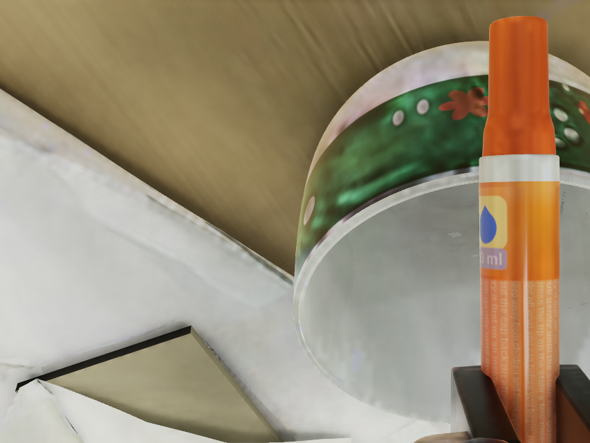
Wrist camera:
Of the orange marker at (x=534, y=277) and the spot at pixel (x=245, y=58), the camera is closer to the orange marker at (x=534, y=277).
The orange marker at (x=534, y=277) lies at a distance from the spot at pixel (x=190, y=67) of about 6.6 inches.
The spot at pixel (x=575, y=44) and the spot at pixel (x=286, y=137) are 4.3 inches apart.
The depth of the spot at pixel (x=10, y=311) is 12.4 inches.
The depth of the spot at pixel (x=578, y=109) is 8.4 inches.
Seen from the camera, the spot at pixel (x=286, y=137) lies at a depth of 11.8 inches.
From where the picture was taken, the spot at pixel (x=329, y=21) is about 10.4 inches away.
